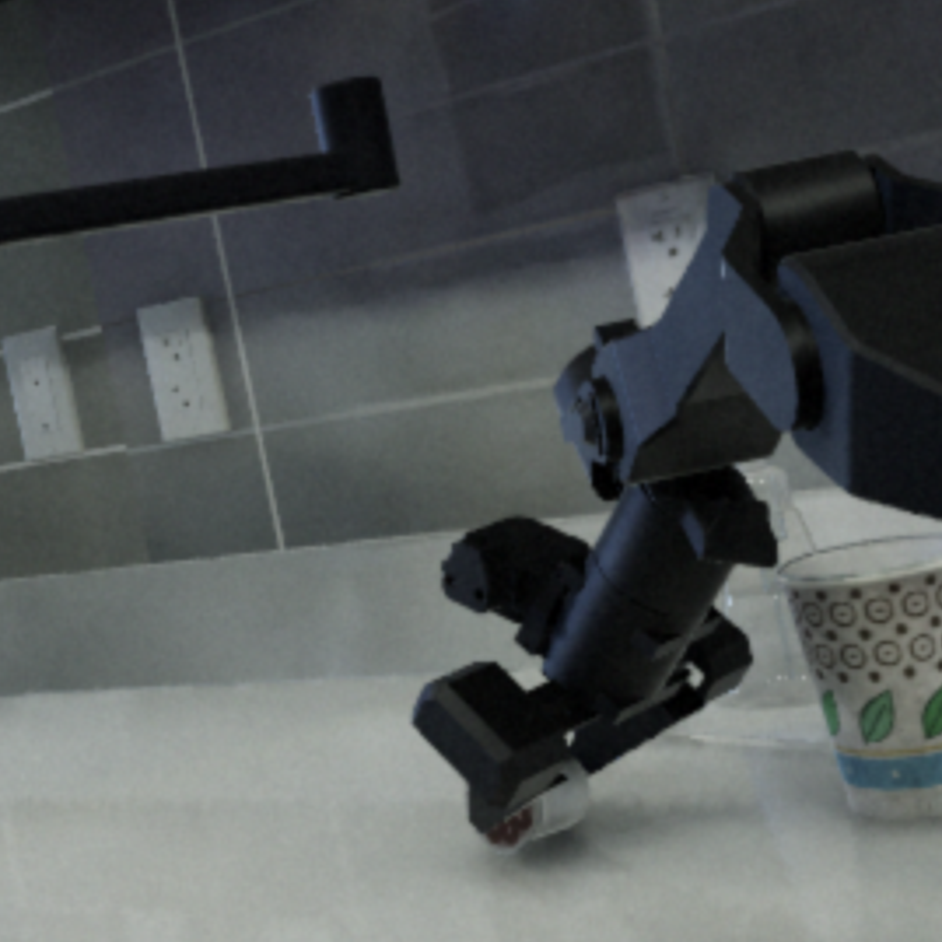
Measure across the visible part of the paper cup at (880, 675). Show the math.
Actual size: about 13.5 cm
Edges: (874, 539), (888, 819)
Size in pixels = sqrt((888 - 874)^2 + (819 - 539)^2) = 280 px
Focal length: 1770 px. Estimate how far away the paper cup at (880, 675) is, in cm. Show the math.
Depth = focal length * actual size / size in pixels = 1770 * 13.5 / 280 = 85.3 cm
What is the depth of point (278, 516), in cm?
142.7
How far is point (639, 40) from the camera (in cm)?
117.2
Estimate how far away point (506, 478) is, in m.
1.291
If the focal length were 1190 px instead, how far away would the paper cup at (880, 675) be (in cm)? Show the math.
Depth = focal length * actual size / size in pixels = 1190 * 13.5 / 280 = 57.4 cm
